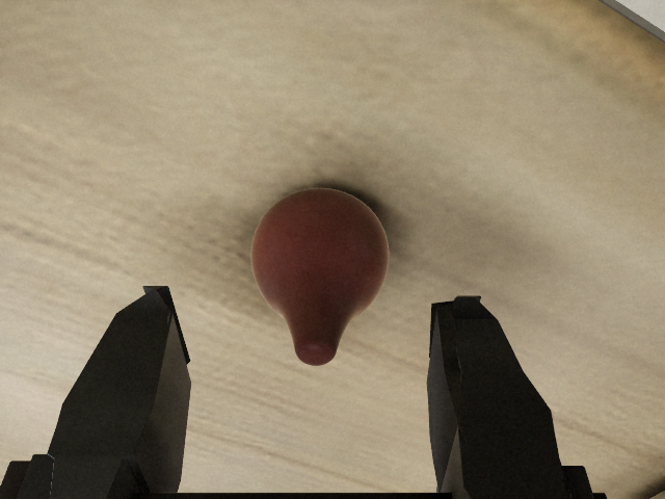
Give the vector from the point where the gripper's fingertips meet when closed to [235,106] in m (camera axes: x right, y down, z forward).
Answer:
(-0.016, -0.047, 0.002)

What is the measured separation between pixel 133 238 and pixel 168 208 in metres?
0.014

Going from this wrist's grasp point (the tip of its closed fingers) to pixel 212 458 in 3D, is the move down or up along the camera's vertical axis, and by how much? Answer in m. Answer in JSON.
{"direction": "down", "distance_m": 0.057}

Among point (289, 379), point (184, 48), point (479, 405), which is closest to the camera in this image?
point (479, 405)

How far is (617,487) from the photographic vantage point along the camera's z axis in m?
0.230

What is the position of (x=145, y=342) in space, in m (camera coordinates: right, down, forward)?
(-0.034, 0.017, 0.115)

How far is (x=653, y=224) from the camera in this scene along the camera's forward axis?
154 millimetres

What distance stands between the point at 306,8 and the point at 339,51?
0.035 feet

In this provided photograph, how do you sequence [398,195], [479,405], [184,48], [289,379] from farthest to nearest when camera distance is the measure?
[289,379]
[398,195]
[184,48]
[479,405]

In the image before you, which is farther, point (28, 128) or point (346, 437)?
point (346, 437)

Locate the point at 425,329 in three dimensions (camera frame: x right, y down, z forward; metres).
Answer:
(0.026, 0.022, 0.179)

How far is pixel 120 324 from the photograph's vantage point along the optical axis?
118 millimetres

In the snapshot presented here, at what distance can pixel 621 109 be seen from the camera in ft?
0.442

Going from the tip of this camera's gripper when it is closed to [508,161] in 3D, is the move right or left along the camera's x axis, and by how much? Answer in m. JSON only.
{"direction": "right", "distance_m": 0.045}

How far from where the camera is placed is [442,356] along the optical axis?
0.115 meters

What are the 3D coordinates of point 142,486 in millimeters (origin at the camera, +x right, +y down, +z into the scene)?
(-31, 39, 105)

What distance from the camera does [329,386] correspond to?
195 mm

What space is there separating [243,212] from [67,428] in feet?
0.222

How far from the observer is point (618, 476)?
22.5 cm

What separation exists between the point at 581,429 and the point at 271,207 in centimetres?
13.3

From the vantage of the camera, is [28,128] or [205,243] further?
[205,243]

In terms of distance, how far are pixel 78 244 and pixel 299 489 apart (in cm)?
12.7

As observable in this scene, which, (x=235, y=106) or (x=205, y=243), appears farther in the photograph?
(x=205, y=243)

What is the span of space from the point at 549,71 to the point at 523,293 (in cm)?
6.3

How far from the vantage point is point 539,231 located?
0.156 meters

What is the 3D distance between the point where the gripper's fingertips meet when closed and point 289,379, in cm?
6.5

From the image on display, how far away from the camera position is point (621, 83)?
0.430 ft
